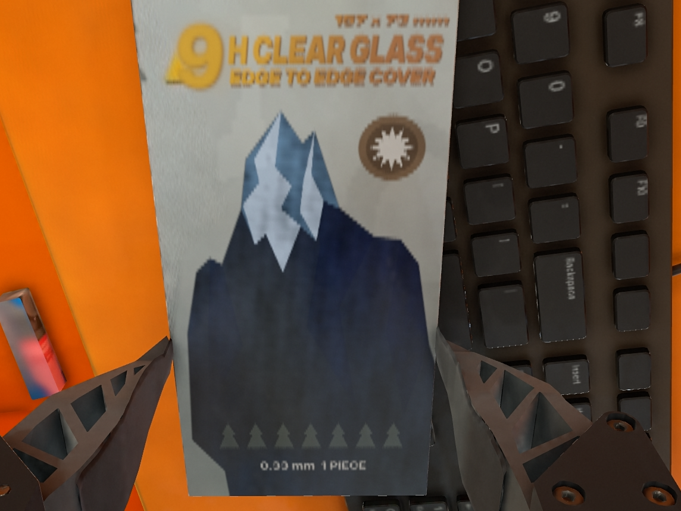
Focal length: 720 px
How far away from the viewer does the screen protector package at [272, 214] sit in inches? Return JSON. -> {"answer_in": 7.3}
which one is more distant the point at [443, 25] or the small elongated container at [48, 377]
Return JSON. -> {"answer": "small elongated container at [48, 377]"}
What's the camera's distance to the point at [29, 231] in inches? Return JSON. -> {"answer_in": 15.9}
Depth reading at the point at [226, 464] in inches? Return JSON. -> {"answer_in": 8.6}
